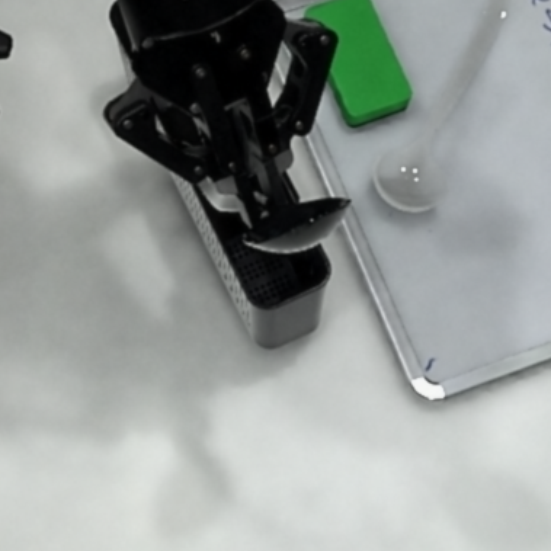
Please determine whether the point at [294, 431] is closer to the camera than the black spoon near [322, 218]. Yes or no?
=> no
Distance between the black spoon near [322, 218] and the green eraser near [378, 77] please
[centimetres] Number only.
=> 41.5
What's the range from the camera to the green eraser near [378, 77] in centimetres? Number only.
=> 102.2
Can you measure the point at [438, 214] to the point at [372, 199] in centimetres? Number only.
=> 5.3
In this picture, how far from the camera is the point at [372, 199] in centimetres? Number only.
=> 101.3
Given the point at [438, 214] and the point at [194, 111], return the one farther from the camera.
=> point at [438, 214]
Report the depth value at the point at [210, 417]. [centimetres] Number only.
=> 96.1
